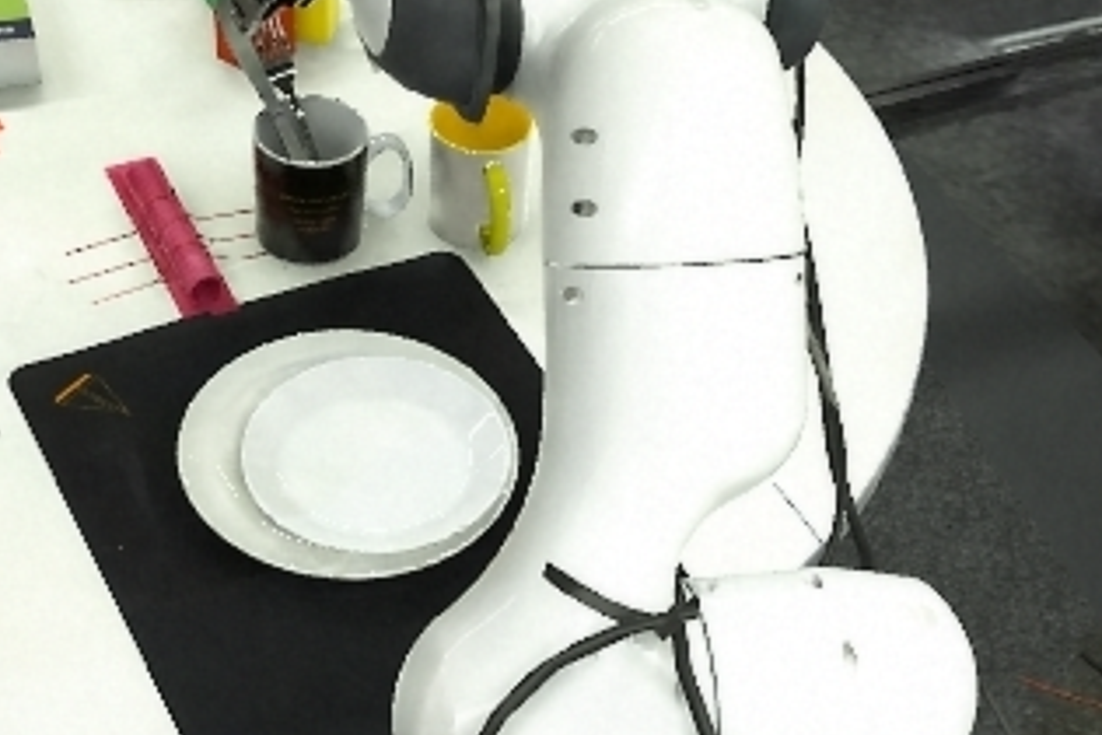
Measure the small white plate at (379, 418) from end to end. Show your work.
Actual size ≈ 18.9 cm
Opposite edges: (241, 455), (510, 455)
Size in the image = 510 − 241 = 269 px
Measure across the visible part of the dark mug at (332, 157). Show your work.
Actual size ≈ 12.6 cm
Opposite edges: (332, 98), (332, 262)
Size in the image = 262 − 98 = 164 px
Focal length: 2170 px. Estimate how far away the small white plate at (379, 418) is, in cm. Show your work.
Distance from the camera = focal length × actual size ÷ size in the image = 2170 × 18.9 ÷ 269 = 152.5 cm
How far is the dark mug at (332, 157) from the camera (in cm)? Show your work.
Distance from the camera = focal length × actual size ÷ size in the image = 2170 × 12.6 ÷ 164 = 166.7 cm
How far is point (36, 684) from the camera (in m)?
1.41
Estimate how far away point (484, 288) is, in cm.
169.7
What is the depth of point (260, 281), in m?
1.69
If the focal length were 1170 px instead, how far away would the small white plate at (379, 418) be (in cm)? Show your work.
Distance from the camera = focal length × actual size ÷ size in the image = 1170 × 18.9 ÷ 269 = 82.2 cm
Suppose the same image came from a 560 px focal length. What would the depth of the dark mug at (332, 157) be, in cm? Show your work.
Distance from the camera = focal length × actual size ÷ size in the image = 560 × 12.6 ÷ 164 = 43.0 cm
